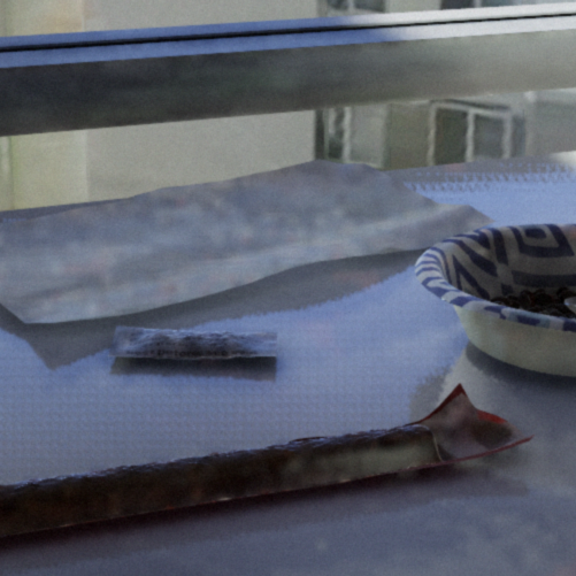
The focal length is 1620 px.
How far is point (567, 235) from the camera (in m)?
0.81
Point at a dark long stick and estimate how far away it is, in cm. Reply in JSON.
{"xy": [266, 467], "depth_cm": 60.1}
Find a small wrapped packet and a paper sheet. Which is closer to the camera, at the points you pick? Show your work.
Small wrapped packet: pixel (186, 345), depth ≈ 73.0 cm
Paper sheet: pixel (101, 240), depth ≈ 88.7 cm
Comparison: 73.0 < 88.7
Answer: small wrapped packet
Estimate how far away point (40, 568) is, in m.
0.55
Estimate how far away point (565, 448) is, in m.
0.65
